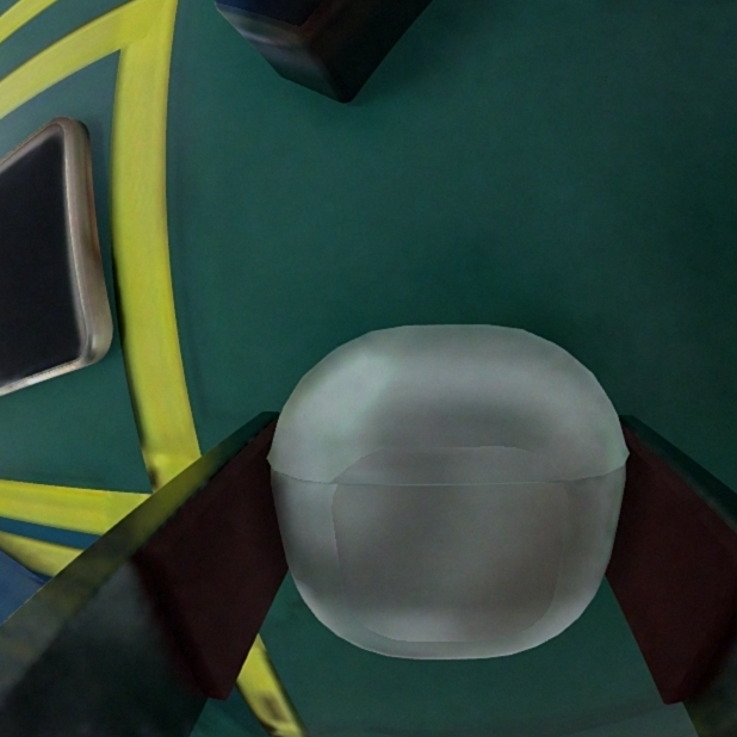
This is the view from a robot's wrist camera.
### Range to the beige cased phone at pixel (4, 256)? Roughly is fine.
Close to 9cm.

### Need the left-right offset of the beige cased phone at pixel (4, 256) wrt the fingertips. Roughly is fine.
Probably 15cm left.

### How much higher or lower than the tool line is the beige cased phone at pixel (4, 256), as seen by the wrist camera? Roughly is fine.
You need 6cm up.

